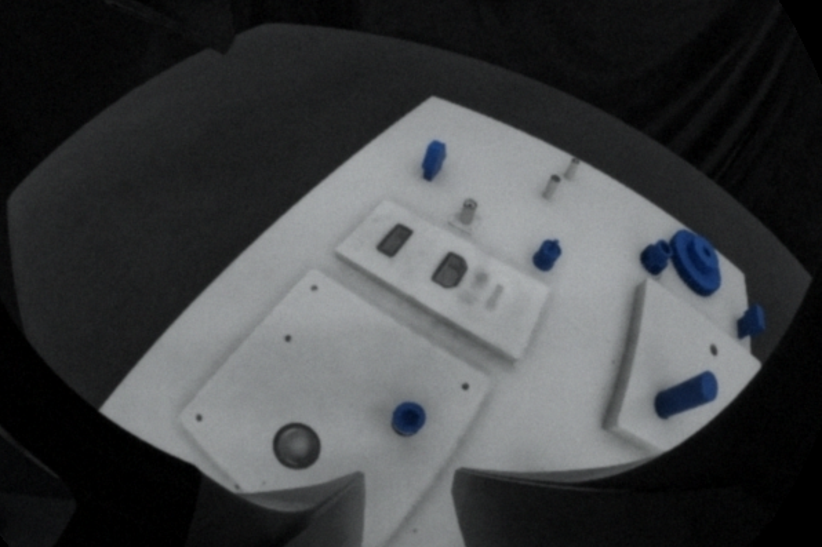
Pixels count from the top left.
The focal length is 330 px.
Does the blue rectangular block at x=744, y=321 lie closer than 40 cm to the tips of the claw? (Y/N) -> Y
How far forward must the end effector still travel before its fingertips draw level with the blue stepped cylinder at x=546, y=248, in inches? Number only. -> 4.1
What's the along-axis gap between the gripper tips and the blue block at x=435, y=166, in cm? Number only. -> 15.0
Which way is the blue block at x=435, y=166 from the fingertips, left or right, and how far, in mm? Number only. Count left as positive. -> -28
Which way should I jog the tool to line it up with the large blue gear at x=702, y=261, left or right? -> right
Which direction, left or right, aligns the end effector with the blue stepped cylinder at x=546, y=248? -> right
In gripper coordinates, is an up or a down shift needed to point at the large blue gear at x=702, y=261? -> up
